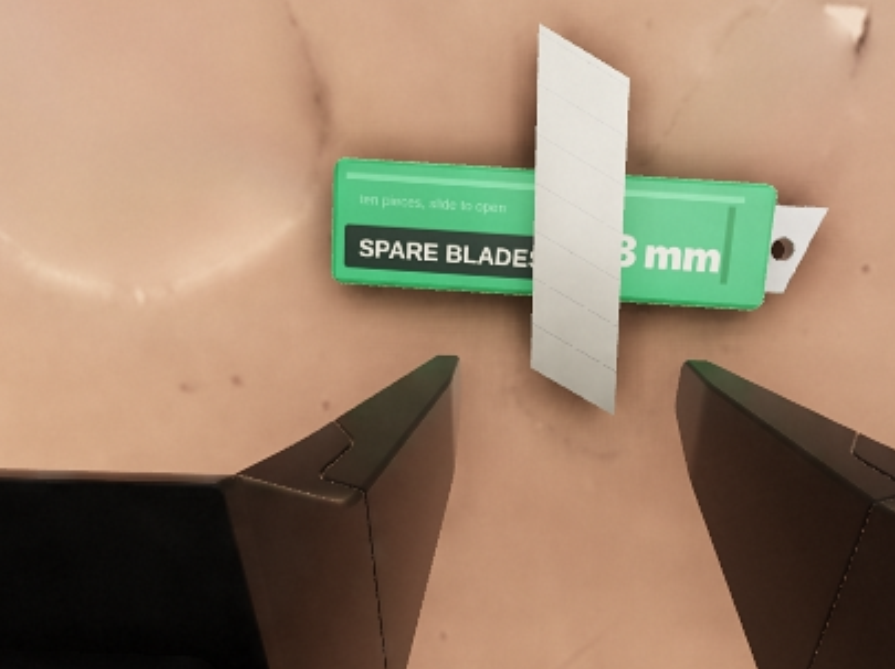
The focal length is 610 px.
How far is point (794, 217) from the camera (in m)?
0.126
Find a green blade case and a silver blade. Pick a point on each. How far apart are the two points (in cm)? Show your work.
Green blade case: pixel (456, 246), depth ≈ 12.8 cm
Silver blade: pixel (562, 164), depth ≈ 12.3 cm
Offset across the image ≈ 2.7 cm
Depth offset = 12.8 − 12.3 = 0.5 cm
Total distance = √(offset across the image² + depth offset²) = √(2.7² + 0.5²) = 2.7 cm
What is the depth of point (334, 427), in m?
0.074
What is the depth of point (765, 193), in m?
0.124
